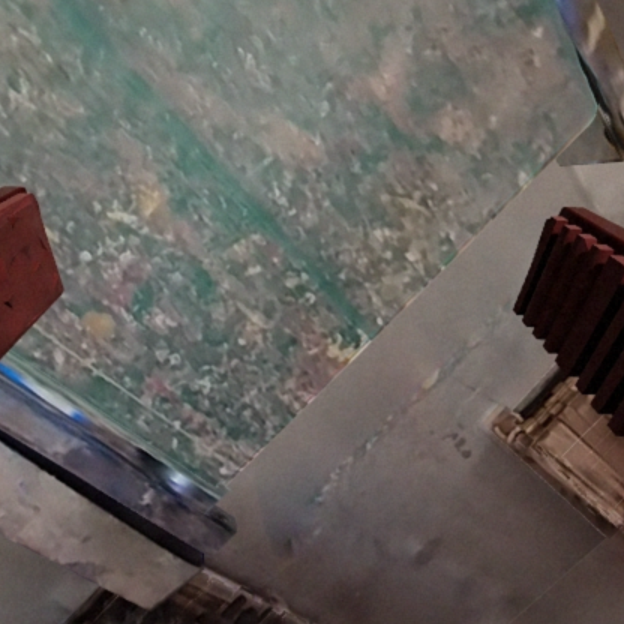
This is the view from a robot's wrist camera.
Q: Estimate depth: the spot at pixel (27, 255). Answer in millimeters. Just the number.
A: 68
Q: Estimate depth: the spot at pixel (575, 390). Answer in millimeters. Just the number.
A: 1486
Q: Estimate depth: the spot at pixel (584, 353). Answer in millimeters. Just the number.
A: 67
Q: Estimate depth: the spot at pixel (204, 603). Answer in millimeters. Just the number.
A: 1377
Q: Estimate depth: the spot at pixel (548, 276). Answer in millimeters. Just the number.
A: 75
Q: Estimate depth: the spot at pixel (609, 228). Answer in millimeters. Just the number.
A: 68
